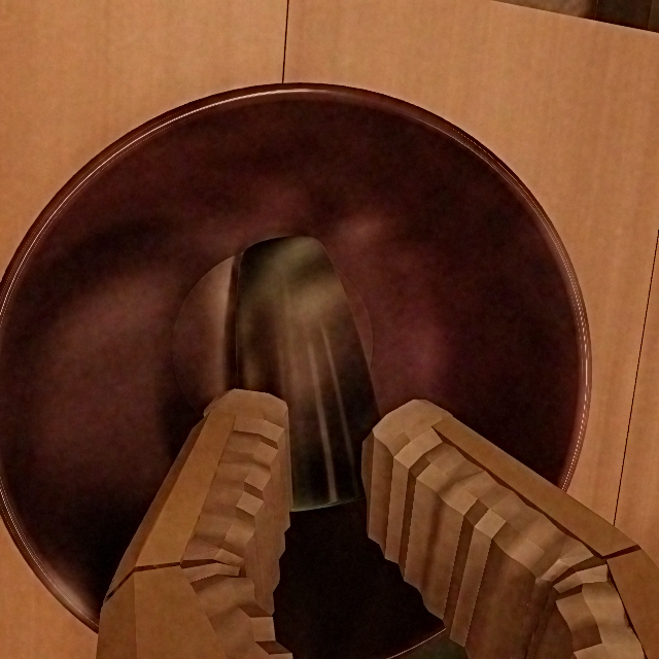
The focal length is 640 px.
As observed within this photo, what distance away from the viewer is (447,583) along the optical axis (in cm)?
11.4

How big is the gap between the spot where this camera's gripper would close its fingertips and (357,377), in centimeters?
4.0

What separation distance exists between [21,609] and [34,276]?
0.141 metres

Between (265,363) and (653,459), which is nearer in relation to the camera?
(265,363)

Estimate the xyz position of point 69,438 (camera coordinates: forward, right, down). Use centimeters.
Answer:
(16.4, -6.7, 2.8)

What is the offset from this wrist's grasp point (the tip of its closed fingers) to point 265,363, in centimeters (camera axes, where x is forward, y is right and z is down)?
(3.5, -1.8, -1.2)

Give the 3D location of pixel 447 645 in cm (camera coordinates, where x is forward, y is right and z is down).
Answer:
(23.9, 4.4, 11.8)

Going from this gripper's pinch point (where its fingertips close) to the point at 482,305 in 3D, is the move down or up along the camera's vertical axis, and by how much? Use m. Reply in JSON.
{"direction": "up", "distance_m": 0.028}

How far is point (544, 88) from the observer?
224 mm

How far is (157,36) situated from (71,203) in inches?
3.68

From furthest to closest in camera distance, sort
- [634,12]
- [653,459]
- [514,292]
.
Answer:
[634,12]
[653,459]
[514,292]

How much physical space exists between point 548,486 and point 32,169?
172mm

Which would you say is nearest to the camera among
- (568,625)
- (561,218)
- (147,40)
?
(568,625)

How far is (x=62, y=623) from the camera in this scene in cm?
21.9

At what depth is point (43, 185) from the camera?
0.196 metres

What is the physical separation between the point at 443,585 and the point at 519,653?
0.056 feet

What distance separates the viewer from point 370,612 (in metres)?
0.173

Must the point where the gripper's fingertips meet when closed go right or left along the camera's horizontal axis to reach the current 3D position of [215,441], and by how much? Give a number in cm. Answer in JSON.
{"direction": "left", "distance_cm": 2.1}

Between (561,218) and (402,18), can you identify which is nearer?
(402,18)

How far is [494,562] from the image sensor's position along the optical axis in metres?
0.098

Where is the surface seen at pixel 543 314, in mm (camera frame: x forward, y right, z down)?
(166, 56, -4)

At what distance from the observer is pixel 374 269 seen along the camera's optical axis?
209 millimetres

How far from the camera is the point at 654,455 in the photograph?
0.260 metres

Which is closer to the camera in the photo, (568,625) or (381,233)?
(568,625)

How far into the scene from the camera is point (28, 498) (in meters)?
0.141

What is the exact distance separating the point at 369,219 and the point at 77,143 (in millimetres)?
92

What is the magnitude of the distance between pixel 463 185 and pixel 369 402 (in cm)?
6.5
